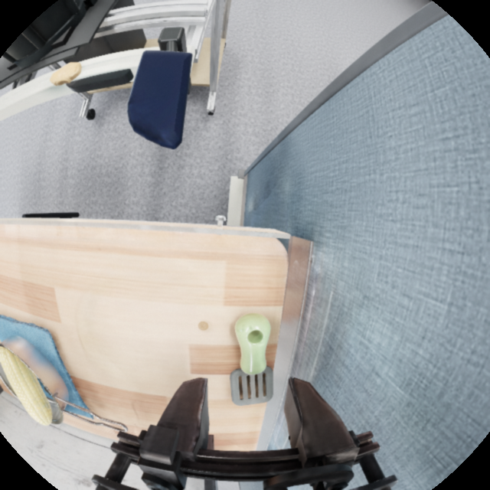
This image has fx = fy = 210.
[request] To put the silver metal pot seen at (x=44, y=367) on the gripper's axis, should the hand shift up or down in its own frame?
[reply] To aim directly at the silver metal pot seen at (x=44, y=367), the end effector must shift, in its own frame, down.
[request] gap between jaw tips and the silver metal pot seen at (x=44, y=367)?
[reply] From the fingertips, the distance to the silver metal pot comes to 17.6 cm.
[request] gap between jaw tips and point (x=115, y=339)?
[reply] From the fingertips, the distance to point (x=115, y=339) comes to 10.3 cm.
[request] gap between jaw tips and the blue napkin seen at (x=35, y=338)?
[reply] From the fingertips, the distance to the blue napkin seen at (x=35, y=338) comes to 18.6 cm.
